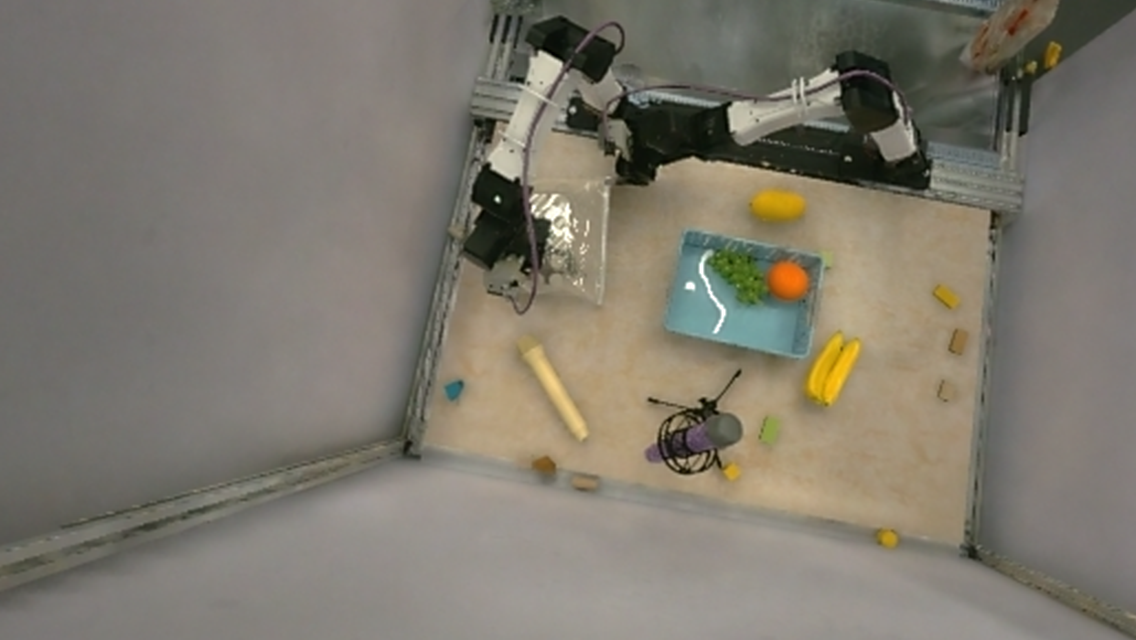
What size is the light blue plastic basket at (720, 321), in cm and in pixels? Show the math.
Actual size ≈ 30.8 cm
Opposite edges: (671, 277), (820, 309)
Size in the image = √((820 − 671)² + (309 − 277)²) = 152 px
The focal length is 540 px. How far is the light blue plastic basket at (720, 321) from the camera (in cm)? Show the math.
Distance from the camera = focal length × actual size ÷ size in the image = 540 × 30.8 ÷ 152 = 109.4 cm
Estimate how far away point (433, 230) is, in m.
1.127
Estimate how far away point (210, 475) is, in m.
0.611
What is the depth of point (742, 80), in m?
1.269
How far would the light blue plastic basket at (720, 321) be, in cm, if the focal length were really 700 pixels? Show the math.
Distance from the camera = focal length × actual size ÷ size in the image = 700 × 30.8 ÷ 152 = 141.8 cm
